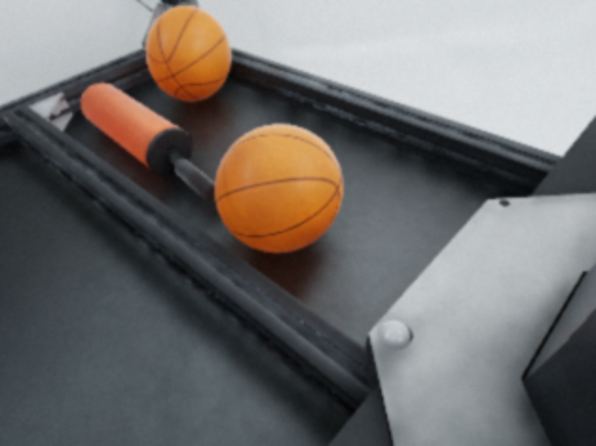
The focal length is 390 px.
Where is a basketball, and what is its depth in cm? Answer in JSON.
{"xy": [192, 71], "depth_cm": 29.2}
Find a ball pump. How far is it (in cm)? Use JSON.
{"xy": [169, 158], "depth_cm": 25.5}
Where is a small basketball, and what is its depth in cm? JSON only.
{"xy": [279, 181], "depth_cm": 16.7}
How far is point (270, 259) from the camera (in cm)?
21.1
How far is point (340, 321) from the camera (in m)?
0.183
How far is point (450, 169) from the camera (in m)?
0.251
